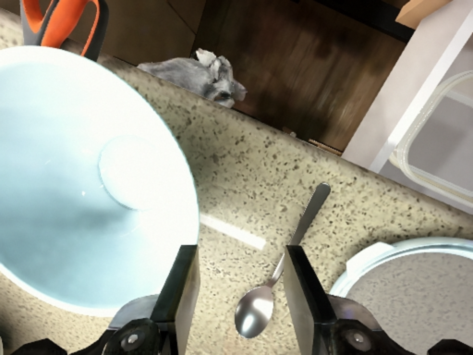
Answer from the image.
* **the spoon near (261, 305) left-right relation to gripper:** Right
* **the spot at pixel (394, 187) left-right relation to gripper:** Right
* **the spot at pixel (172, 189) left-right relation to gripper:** Left
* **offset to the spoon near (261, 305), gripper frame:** Right 2.7 cm; down 14.0 cm; forward 10.9 cm
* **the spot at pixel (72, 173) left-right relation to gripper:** Left
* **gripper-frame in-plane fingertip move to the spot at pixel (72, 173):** Left 16.4 cm; up 1.2 cm
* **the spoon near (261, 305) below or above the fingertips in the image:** Below
